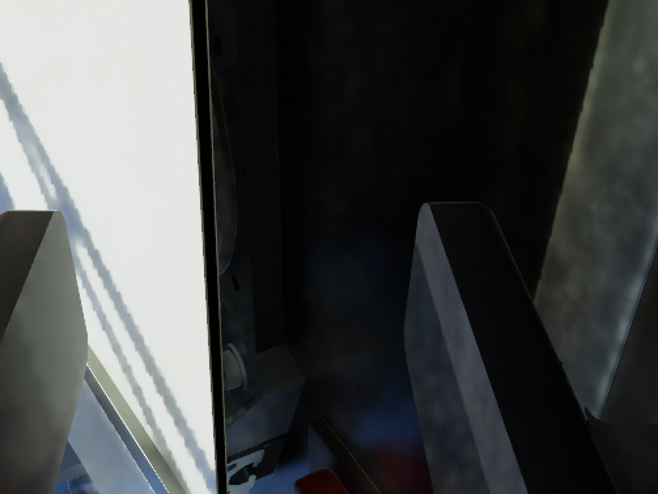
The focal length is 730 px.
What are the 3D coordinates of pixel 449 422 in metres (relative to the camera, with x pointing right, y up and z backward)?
(0.011, -0.015, -0.065)

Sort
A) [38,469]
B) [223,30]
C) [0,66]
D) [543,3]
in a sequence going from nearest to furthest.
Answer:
[38,469]
[543,3]
[0,66]
[223,30]

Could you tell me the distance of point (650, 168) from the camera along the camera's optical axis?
0.098 metres

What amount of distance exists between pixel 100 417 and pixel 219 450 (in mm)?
79

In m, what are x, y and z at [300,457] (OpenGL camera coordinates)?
(-0.010, -0.073, -0.254)

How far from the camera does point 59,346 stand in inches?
2.84

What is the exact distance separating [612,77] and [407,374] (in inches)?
3.53

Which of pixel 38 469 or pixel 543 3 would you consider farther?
pixel 543 3

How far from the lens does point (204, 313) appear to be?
0.113 meters

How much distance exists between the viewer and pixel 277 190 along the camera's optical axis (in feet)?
0.670

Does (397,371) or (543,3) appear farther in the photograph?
(397,371)

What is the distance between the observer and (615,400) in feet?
0.390

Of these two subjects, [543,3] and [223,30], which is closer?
[543,3]

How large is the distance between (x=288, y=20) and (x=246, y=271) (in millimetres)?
77

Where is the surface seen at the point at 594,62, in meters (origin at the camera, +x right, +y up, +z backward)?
(0.035, 0.025, -0.101)

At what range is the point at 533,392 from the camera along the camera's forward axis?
0.054 metres

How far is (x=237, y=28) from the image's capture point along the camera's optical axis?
6.86 inches

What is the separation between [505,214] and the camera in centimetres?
12.5

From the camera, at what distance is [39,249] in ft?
0.216

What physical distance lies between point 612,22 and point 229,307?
0.167 metres

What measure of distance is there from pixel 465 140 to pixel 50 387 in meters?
0.085

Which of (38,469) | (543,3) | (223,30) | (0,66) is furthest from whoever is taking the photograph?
(223,30)
